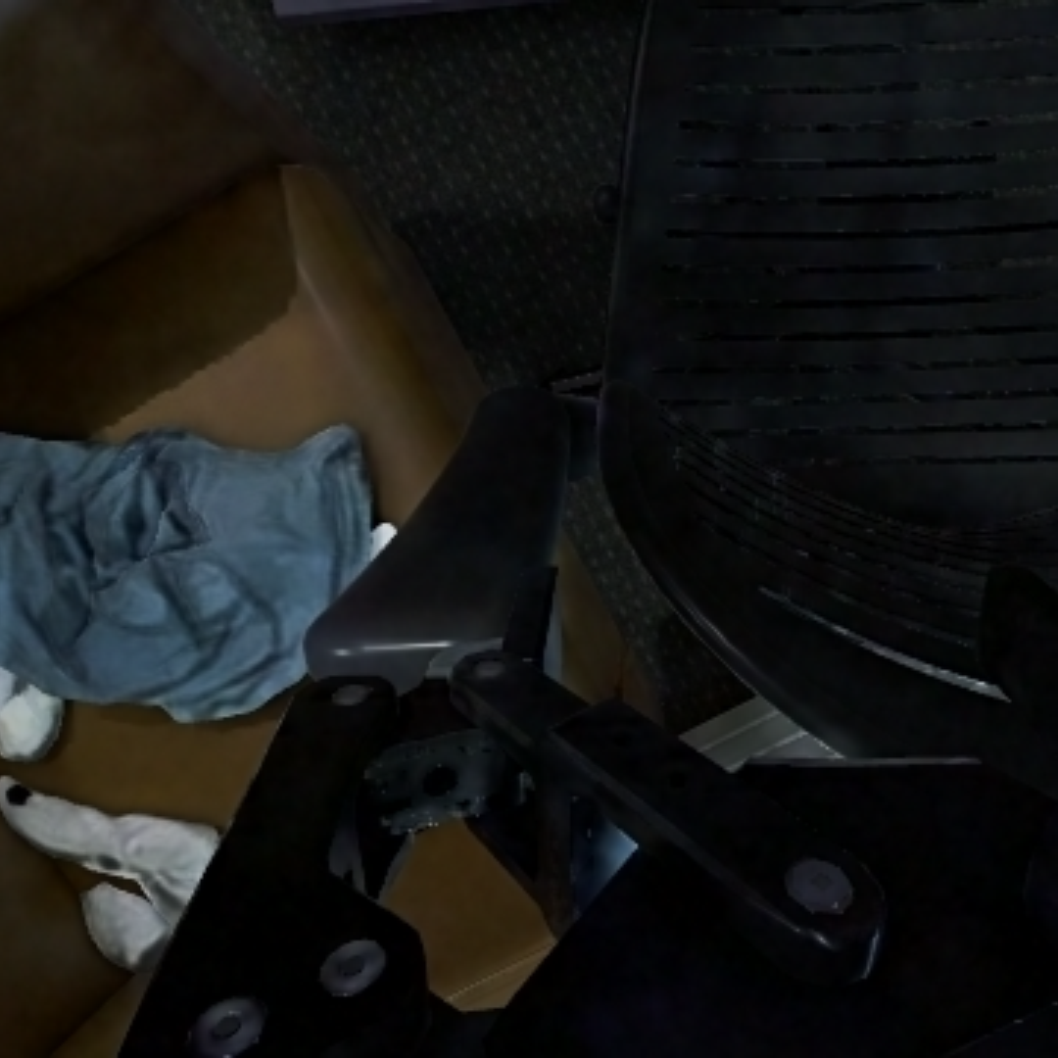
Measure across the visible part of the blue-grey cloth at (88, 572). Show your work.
True size ~ 21.3 cm
Endpoints: (87, 441), (89, 701)
Size in pixels = sqrt((89 - 87)**2 + (701 - 441)**2) = 260 px
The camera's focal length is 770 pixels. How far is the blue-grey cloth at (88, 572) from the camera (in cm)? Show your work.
Distance = focal length * true size / size in pixels = 770 * 21.3 / 260 = 63.1 cm
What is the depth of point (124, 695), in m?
0.609
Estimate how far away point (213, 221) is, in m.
0.626
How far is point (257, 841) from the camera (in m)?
0.080
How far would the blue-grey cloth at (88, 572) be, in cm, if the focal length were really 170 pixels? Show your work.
Distance = focal length * true size / size in pixels = 170 * 21.3 / 260 = 13.9 cm
